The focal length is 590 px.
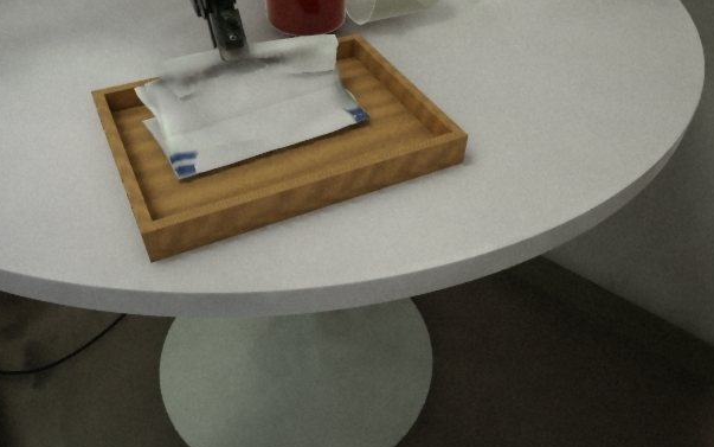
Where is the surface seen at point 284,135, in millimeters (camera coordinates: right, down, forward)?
(-53, -64, 433)

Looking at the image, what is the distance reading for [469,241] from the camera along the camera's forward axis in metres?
0.38

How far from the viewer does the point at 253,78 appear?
0.46 metres

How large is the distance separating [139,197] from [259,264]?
86mm

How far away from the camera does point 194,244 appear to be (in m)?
0.37

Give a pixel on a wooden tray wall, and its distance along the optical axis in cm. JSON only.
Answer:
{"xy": [291, 196], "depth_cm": 37.9}

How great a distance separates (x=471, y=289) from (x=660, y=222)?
415mm

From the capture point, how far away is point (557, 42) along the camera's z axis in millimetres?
582

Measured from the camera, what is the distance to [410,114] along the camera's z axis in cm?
47.0

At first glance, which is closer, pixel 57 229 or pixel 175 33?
pixel 57 229

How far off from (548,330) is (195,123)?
1011 mm

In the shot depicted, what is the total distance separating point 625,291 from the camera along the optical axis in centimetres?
118.2

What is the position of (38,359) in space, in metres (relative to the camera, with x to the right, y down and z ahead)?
(-0.628, 0.268, 1.158)

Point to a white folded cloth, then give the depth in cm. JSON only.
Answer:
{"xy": [190, 121], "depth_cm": 43.2}

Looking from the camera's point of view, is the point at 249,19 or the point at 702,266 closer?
the point at 249,19

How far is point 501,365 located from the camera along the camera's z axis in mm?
1181

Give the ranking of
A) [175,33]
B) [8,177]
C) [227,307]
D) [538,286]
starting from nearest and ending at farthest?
1. [227,307]
2. [8,177]
3. [175,33]
4. [538,286]

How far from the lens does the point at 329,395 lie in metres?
1.08

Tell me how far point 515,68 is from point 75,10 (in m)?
0.44
